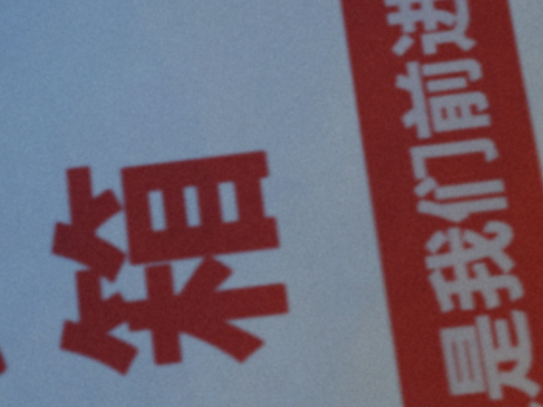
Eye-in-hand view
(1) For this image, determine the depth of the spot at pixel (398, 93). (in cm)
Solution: Approx. 14.1 centimeters
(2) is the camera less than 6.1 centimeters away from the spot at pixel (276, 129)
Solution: No
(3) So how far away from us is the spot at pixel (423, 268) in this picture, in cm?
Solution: Approx. 13.4 centimeters
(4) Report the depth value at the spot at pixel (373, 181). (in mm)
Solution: Approx. 137 millimeters
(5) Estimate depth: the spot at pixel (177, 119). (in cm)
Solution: Approx. 13.9 centimeters
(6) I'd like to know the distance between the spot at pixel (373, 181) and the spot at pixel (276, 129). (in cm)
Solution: Approx. 1.4 centimeters
